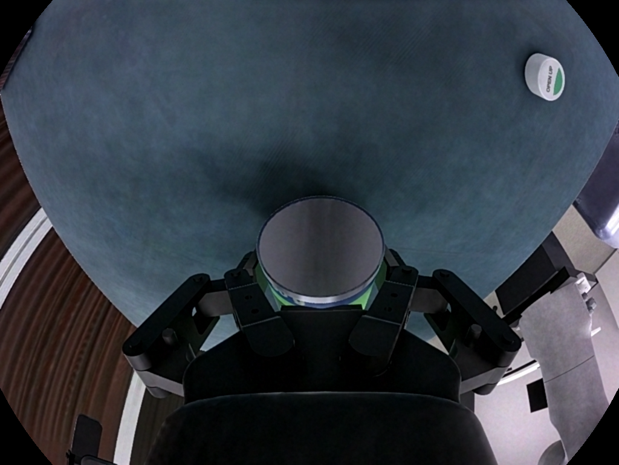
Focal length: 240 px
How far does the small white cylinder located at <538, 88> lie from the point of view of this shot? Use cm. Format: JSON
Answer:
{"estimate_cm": 8.0}
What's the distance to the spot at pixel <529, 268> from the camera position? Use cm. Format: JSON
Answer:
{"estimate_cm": 29.1}
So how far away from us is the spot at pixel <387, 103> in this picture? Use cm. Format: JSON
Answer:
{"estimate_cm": 12.2}
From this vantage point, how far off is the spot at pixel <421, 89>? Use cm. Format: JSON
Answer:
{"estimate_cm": 11.2}
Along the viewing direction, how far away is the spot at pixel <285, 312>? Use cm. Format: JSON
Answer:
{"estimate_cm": 8.3}
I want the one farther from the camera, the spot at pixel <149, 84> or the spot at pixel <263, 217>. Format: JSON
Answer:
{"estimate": "spot at pixel <263, 217>"}
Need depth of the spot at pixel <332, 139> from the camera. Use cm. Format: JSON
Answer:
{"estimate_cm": 14.2}
